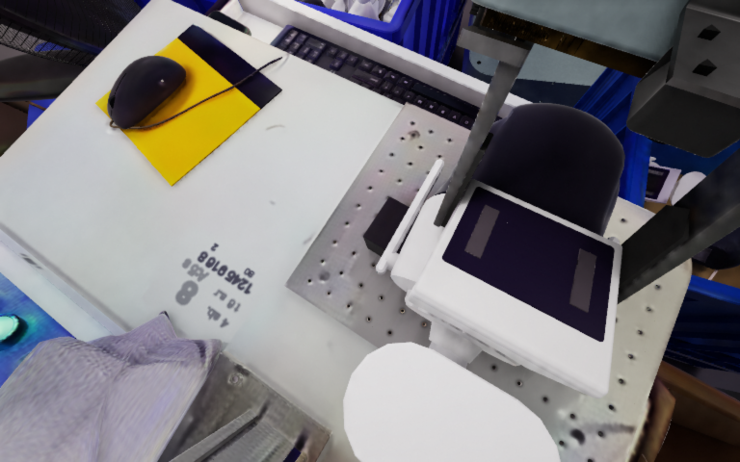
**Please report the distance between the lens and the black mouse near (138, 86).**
38.0 cm

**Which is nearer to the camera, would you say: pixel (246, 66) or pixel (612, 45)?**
pixel (612, 45)

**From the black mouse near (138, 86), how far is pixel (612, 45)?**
48.2 cm

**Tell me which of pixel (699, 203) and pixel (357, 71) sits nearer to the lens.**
pixel (699, 203)

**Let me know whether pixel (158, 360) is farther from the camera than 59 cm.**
no

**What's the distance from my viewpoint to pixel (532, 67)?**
88.9 cm

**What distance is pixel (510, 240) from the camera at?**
15.6 cm

